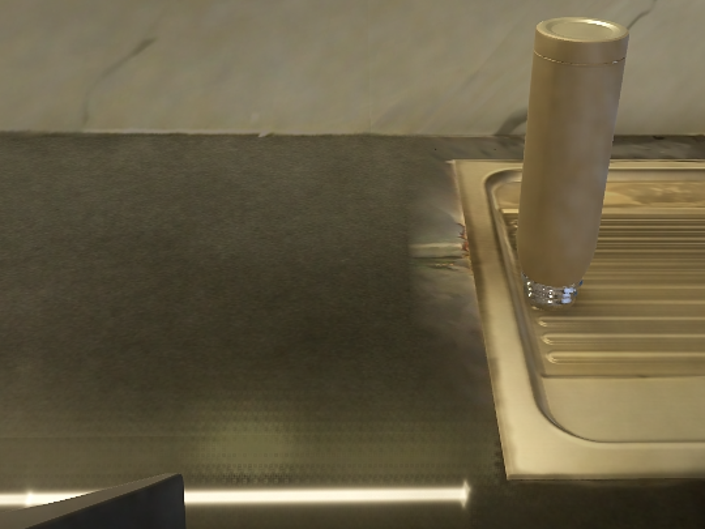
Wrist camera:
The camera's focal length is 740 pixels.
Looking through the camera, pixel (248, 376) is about 0.553 m away.
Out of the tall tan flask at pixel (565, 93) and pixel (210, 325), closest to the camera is the tall tan flask at pixel (565, 93).
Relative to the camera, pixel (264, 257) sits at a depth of 0.689 m.
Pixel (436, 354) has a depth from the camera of 0.565 m.
